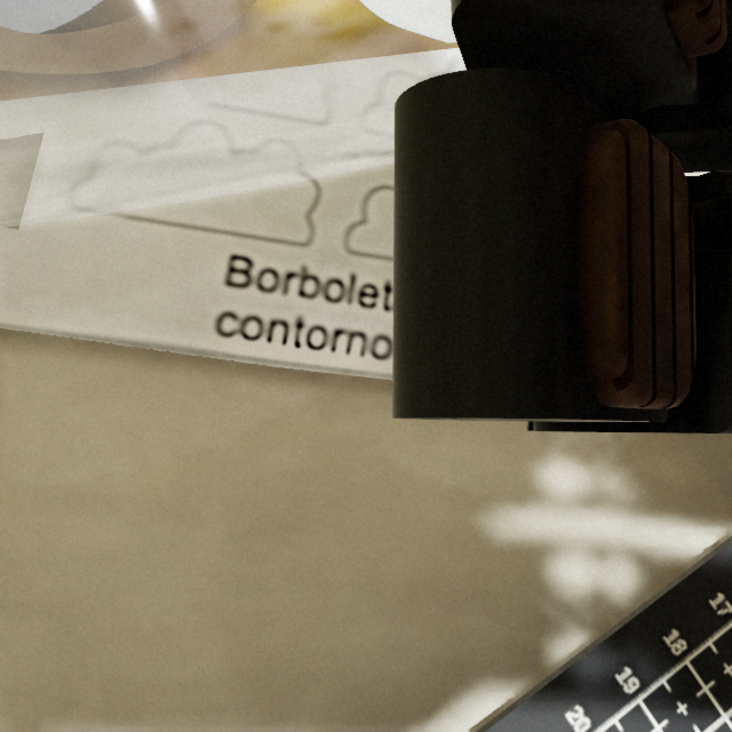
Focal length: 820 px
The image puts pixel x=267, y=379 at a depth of 5.3 inches.
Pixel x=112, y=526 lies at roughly 4.9 inches from the camera.
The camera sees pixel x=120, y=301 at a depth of 5.2 inches.
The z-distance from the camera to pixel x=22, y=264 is 5.2 inches.
